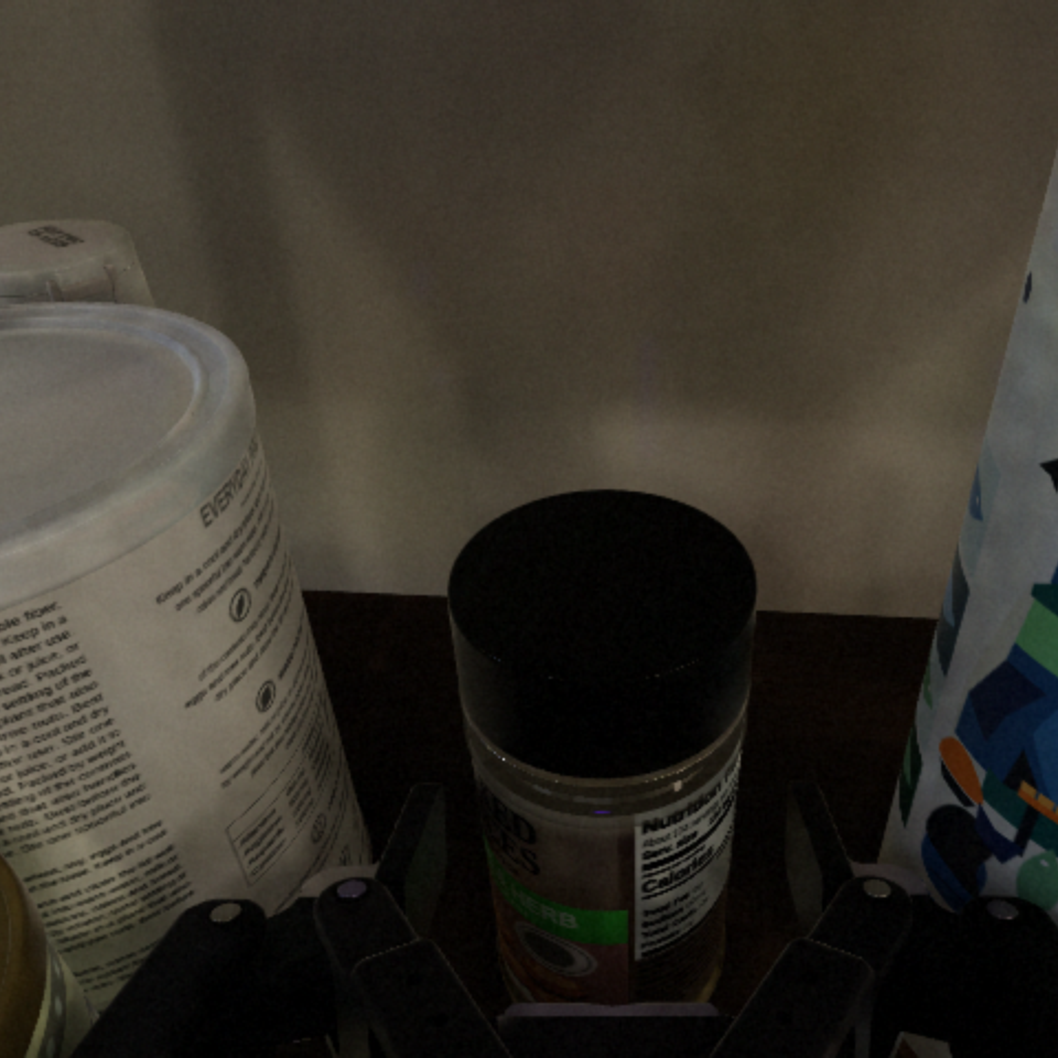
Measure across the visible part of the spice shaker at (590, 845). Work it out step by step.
True size ≈ 4.9 cm
Edges: (485, 849), (731, 840)
Apparent size = √((731 - 485)² + (849 - 840)²) = 246 px
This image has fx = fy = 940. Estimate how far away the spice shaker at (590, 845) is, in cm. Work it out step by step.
Depth = focal length · true size / apparent size = 940 · 4.9 / 246 = 18.7 cm
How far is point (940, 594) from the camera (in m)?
0.449
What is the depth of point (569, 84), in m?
0.339
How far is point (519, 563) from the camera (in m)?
0.166
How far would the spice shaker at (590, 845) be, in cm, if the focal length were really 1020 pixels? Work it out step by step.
Depth = focal length · true size / apparent size = 1020 · 4.9 / 246 = 20.3 cm
